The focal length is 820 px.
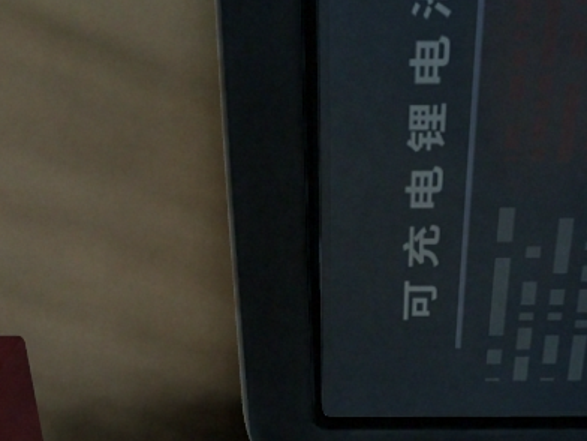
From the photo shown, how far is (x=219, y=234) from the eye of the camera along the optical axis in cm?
10.5

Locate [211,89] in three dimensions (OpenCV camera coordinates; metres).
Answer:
(-0.010, -0.015, 0.097)

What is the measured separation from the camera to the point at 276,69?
0.08 meters

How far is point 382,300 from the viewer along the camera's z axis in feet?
0.28

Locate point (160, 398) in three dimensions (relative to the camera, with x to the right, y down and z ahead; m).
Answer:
(-0.018, 0.025, 0.115)

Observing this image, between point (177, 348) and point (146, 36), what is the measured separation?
0.137ft

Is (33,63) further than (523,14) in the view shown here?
Yes

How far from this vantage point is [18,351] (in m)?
0.07

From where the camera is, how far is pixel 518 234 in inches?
3.24

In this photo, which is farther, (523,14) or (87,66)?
(87,66)

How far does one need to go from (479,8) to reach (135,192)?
0.162 feet

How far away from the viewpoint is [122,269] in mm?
107

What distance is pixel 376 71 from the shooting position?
0.251 feet

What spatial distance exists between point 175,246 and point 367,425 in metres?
0.03

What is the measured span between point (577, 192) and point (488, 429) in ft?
0.10

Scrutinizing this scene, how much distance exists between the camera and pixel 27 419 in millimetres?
70

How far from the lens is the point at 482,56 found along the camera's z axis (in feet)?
0.25

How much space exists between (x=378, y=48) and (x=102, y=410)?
0.07 meters

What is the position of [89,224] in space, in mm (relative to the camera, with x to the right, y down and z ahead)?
(-26, 0, 105)
